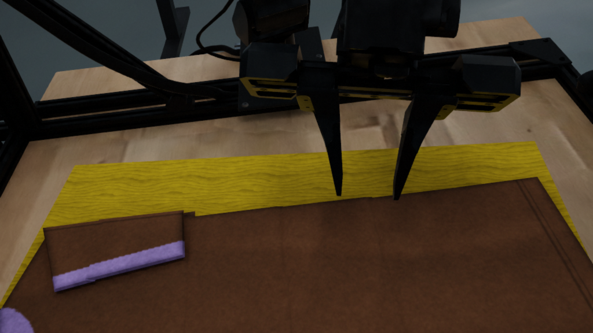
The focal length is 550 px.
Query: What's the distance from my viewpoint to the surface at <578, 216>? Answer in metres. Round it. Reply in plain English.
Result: Roughly 0.56 metres from the viewpoint.
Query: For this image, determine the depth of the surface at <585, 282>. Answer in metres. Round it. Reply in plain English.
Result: 0.37 metres, roughly.
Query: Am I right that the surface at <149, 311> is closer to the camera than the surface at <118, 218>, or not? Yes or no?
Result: yes
